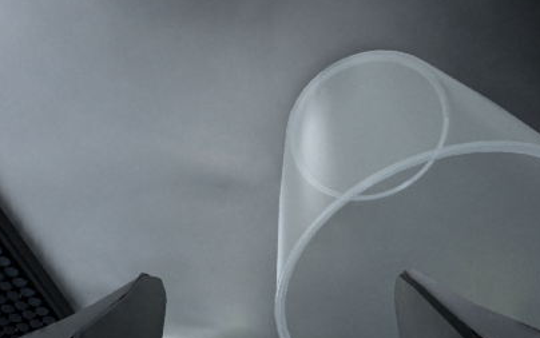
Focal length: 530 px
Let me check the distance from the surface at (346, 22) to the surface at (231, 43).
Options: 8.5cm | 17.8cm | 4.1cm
4.1cm
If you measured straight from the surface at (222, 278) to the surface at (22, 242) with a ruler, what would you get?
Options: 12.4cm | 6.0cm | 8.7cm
8.7cm
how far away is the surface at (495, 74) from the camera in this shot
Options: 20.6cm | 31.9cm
20.6cm
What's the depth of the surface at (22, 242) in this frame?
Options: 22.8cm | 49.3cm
22.8cm
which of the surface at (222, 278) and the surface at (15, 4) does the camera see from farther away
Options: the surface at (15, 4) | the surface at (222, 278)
the surface at (222, 278)
